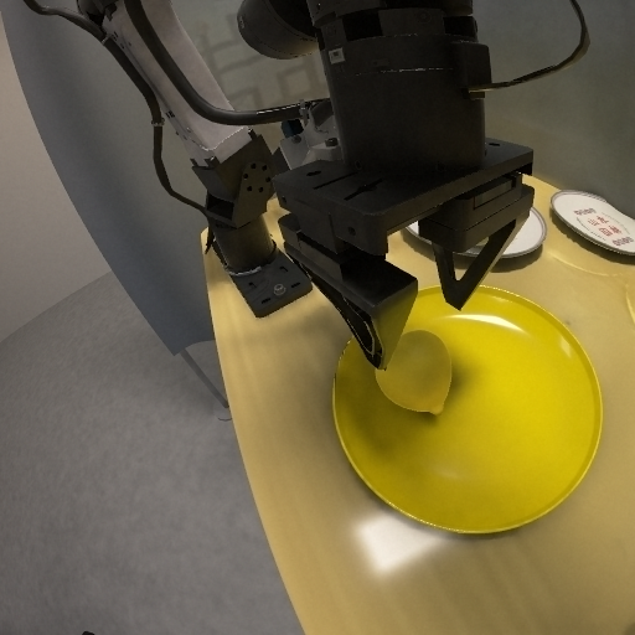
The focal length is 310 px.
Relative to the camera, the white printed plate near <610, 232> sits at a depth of 29.2 centimetres.
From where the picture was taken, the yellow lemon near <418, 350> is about 17.9 centimetres away.
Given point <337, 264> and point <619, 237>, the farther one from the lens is point <619, 237>.
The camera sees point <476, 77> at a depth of 6.2 centimetres.
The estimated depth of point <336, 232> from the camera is 9.1 centimetres.
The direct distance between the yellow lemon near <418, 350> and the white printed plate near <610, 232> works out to 40.6 centimetres.
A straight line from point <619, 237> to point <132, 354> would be 186.3 centimetres long.
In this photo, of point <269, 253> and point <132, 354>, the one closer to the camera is point <269, 253>.
